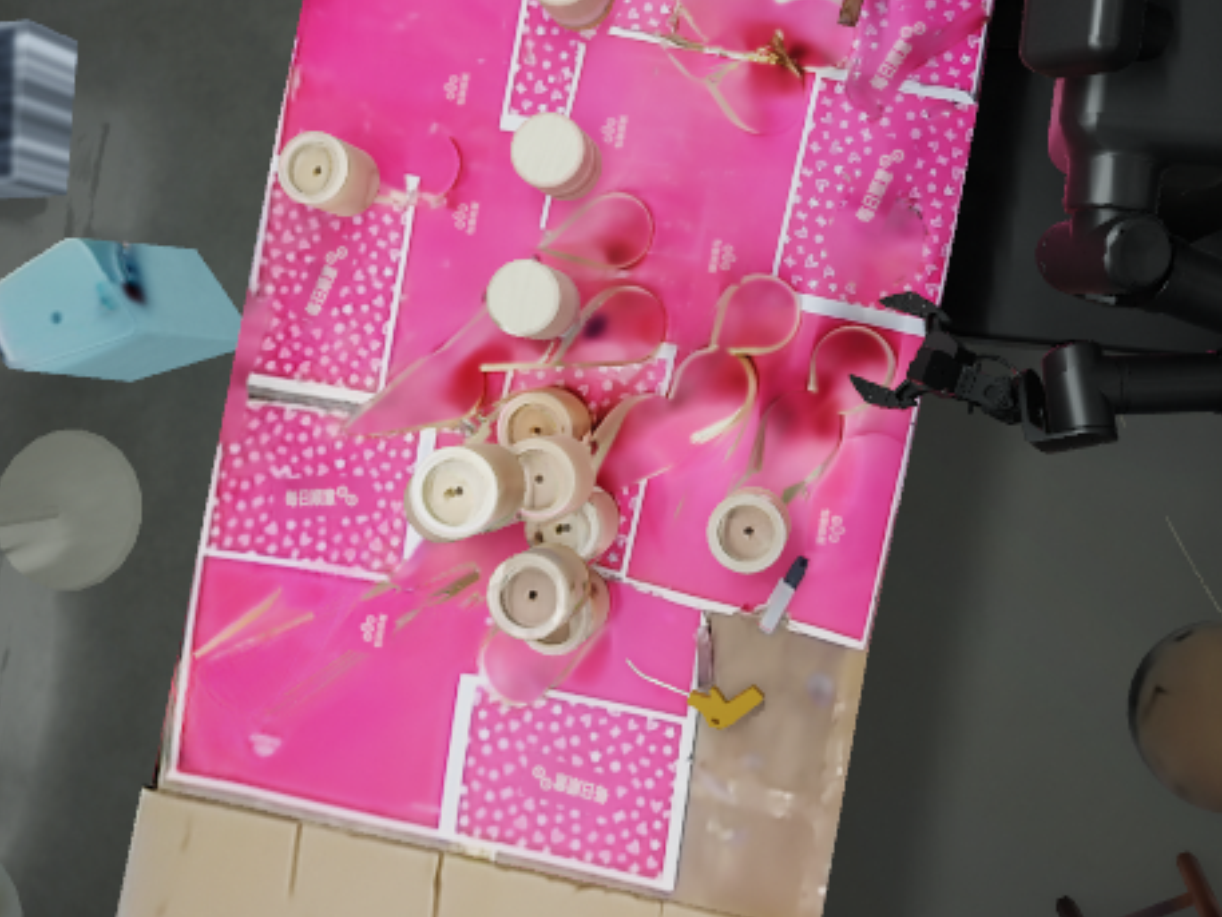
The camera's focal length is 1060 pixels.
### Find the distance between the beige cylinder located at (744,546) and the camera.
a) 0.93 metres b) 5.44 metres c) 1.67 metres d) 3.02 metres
c)

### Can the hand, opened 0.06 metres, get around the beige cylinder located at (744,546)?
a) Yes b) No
b)

